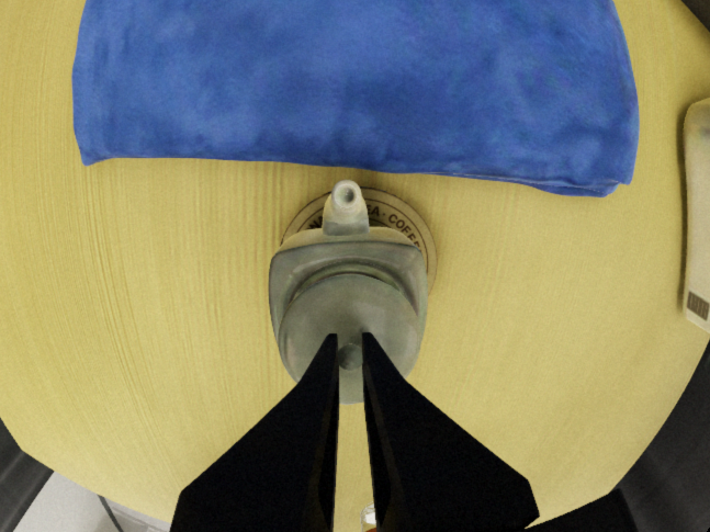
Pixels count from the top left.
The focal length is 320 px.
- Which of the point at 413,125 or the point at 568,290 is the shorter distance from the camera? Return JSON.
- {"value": "point at 413,125"}
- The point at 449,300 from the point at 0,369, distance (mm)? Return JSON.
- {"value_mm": 580}
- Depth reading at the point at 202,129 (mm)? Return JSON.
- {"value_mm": 132}
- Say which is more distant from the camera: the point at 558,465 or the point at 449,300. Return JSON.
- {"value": "point at 558,465"}
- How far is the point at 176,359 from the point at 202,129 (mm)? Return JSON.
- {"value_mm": 175}
